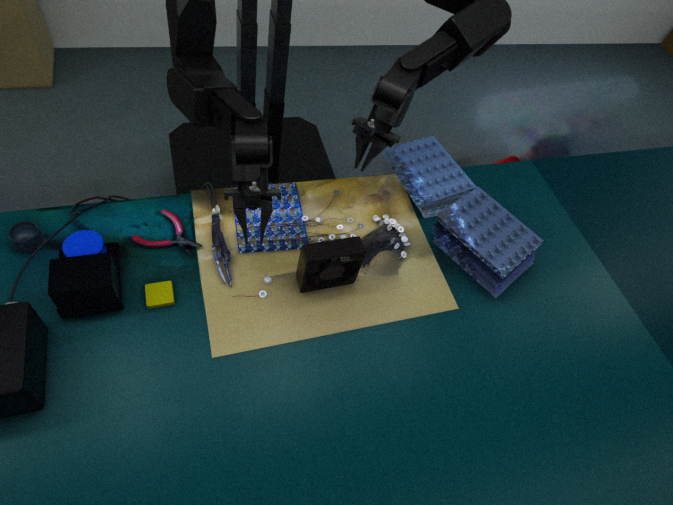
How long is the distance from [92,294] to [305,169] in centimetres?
115.5

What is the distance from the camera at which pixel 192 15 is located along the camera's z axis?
974mm

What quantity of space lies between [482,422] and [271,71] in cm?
112.4

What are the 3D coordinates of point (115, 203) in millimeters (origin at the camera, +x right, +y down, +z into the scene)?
(-476, -106, 1003)

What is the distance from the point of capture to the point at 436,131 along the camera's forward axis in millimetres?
2508

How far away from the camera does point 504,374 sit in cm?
93.1

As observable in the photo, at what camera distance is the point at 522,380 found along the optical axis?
0.930 meters

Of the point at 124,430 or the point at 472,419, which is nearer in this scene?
the point at 124,430

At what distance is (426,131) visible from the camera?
249.5 cm

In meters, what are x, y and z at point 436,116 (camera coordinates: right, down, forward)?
(0.557, -0.755, 2.583)

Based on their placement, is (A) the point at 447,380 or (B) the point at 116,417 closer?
(B) the point at 116,417

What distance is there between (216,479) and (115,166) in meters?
1.642

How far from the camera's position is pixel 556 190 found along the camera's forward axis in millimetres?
1275

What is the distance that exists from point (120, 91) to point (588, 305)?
2217mm

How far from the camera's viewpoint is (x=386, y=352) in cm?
91.4

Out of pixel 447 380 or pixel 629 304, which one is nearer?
pixel 447 380

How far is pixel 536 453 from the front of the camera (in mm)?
851
